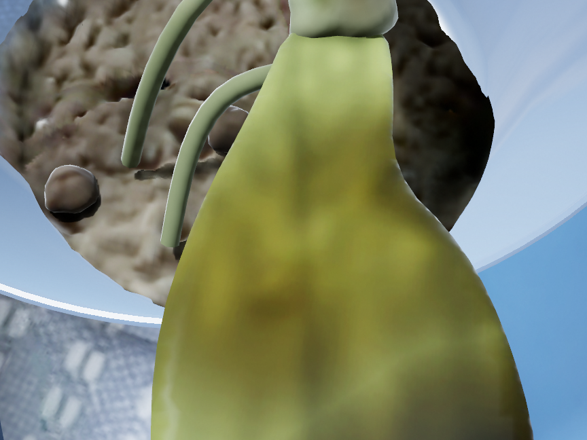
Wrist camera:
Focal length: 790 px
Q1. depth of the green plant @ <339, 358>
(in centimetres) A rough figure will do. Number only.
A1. 10

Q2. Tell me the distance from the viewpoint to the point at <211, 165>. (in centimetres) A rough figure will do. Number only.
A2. 20

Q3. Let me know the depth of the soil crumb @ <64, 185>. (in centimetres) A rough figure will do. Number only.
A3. 19

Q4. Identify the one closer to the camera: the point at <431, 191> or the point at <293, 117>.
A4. point at <293, 117>

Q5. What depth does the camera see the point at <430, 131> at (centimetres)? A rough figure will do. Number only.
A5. 21

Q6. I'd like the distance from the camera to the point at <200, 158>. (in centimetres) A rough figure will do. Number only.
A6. 21

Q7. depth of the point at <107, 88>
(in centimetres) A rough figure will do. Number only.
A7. 22

